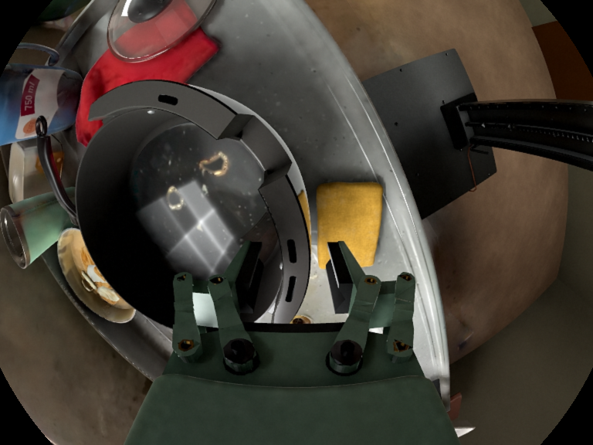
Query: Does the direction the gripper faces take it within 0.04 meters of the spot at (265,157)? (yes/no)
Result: no
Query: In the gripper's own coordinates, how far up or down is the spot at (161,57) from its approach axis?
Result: 0.198 meters up
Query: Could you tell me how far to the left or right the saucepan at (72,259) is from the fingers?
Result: 0.381 meters to the left
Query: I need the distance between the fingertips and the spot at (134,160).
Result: roughly 0.234 meters
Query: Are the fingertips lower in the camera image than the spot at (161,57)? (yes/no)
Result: yes
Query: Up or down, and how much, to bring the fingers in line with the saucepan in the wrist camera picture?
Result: 0.069 meters down
